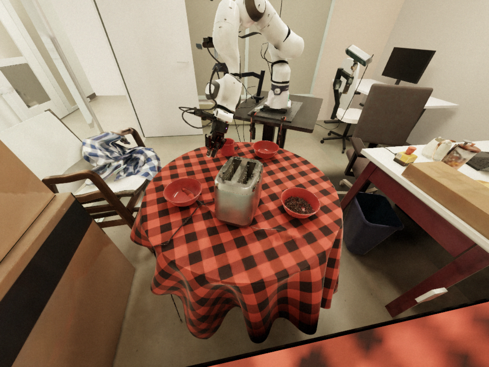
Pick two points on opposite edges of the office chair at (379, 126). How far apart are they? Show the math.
Physical size ≈ 46.3 cm
Opposite edges: (359, 116), (406, 140)
Apparent size = √((406 - 359)² + (140 - 116)²) = 53 px
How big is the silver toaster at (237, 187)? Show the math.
Physical size ≈ 26.8 cm
Opposite edges: (231, 224), (242, 157)
Apparent size = √((242 - 231)² + (224 - 157)²) = 68 px
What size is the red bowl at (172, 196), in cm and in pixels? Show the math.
Physical size ≈ 15.7 cm
Opposite edges: (163, 192), (201, 192)
Apparent size = 201 - 163 = 38 px
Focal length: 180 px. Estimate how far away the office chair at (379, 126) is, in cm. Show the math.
Depth = focal length · physical size / apparent size = 180 · 46.3 / 53 = 157.2 cm
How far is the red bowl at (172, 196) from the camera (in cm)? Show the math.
Depth = focal length · physical size / apparent size = 180 · 15.7 / 38 = 74.4 cm
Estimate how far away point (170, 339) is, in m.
1.002
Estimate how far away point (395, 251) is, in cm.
145.5
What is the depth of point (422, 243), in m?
1.516
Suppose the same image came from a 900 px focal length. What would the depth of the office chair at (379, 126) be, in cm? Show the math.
Depth = focal length · physical size / apparent size = 900 · 46.3 / 53 = 786.2 cm
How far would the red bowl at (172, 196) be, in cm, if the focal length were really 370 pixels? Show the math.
Depth = focal length · physical size / apparent size = 370 · 15.7 / 38 = 152.9 cm
